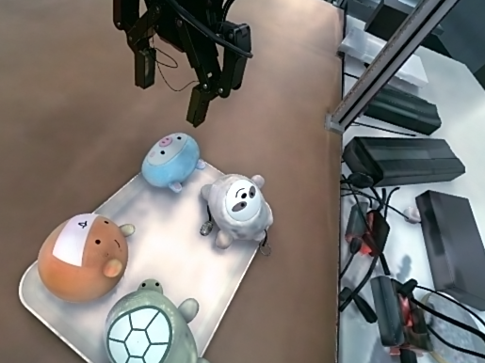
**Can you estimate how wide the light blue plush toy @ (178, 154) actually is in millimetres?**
70 mm.

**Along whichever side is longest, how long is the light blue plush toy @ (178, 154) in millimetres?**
103 mm.

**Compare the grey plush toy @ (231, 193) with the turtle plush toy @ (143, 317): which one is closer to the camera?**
The turtle plush toy.

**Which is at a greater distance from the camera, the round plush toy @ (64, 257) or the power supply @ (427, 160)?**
The power supply.

